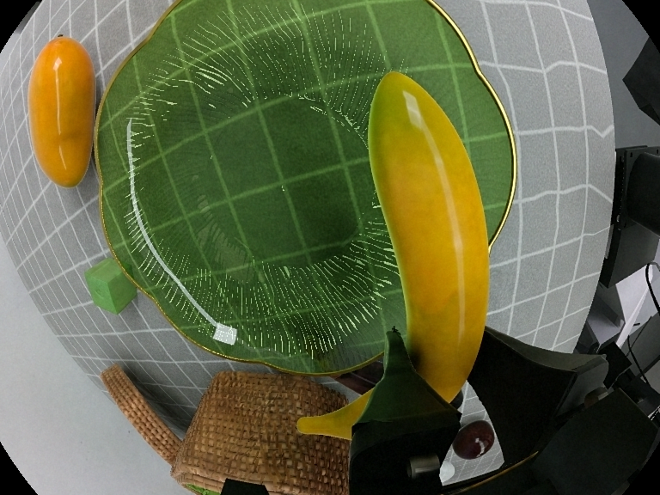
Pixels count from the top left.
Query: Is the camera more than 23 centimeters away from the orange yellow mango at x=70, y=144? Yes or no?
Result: no
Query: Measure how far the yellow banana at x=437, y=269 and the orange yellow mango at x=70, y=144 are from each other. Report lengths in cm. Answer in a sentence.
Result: The straight-line distance between the yellow banana at x=437, y=269 and the orange yellow mango at x=70, y=144 is 22.4 centimeters.
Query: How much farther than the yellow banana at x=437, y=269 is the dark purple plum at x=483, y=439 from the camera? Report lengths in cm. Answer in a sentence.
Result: The depth of the dark purple plum at x=483, y=439 exceeds that of the yellow banana at x=437, y=269 by 16.7 centimeters.
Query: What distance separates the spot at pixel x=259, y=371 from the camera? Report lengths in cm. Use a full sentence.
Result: The camera's distance to the spot at pixel x=259, y=371 comes out to 23.3 centimeters.
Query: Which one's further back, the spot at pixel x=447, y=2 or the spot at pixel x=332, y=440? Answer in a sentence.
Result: Between the spot at pixel x=447, y=2 and the spot at pixel x=332, y=440, the one lying at greater depth is the spot at pixel x=332, y=440.
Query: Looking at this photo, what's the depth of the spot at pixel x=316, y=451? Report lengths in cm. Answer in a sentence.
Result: The spot at pixel x=316, y=451 lies at roughly 16.5 centimeters from the camera.
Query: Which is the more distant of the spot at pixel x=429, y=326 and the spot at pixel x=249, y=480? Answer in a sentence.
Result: Depth comparison of the spot at pixel x=429, y=326 and the spot at pixel x=249, y=480: the farther is the spot at pixel x=249, y=480.
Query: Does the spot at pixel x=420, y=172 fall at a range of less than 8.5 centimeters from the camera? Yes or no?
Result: yes
